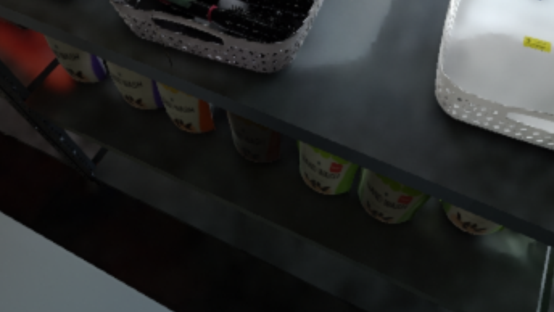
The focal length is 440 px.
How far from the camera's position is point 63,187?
1.431 m

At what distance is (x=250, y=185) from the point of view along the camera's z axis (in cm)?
90.2

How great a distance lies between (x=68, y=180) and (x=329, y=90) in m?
1.176

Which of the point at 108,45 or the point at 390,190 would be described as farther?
the point at 390,190

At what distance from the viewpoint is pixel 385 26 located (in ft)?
1.900

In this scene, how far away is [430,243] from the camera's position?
83.1 cm

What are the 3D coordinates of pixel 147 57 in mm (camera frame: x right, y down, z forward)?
(-168, -129, 569)

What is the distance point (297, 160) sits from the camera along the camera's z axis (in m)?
0.924

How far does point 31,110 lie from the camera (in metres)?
1.003

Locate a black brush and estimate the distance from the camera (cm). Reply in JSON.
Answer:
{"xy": [303, 4], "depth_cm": 55.8}

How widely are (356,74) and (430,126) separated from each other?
0.112 metres

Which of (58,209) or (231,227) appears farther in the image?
(58,209)

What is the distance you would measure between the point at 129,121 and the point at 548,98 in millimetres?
810

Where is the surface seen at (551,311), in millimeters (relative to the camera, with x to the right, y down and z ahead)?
(490, 277, 771)

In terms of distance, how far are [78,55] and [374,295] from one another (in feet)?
3.043

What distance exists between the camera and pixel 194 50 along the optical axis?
0.566 metres

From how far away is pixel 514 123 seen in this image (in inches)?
17.83

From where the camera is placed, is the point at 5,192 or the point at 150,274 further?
the point at 5,192
